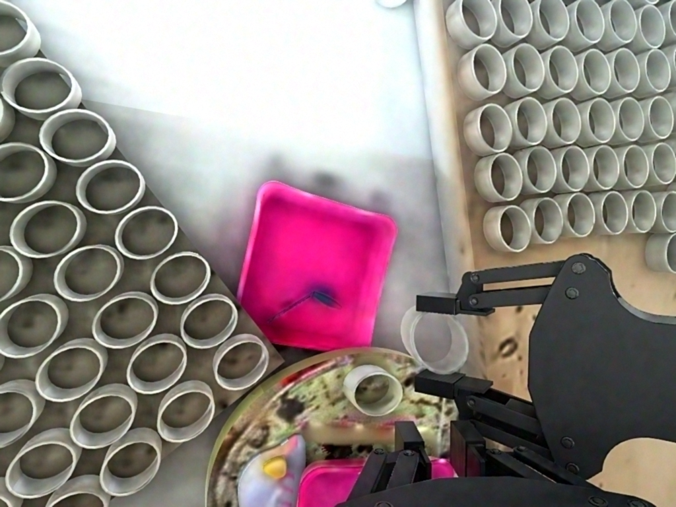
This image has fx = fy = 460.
how much further forward from the fingertips to the ring at pixel (459, 344) ~1.6 in
how much further forward from the fingertips to the rings at pixel (72, 438) ~2.5 in
how much further forward from the fingertips to pixel (533, 27) ~5.7 in
how much further forward from the fingertips to pixel (367, 332) ~5.5 in
how much further forward from the fingertips to pixel (88, 40) ~4.4 in
The ring at pixel (459, 344) relative to the end effector axis, up/down, as seen from the wrist camera? 1.2 in up
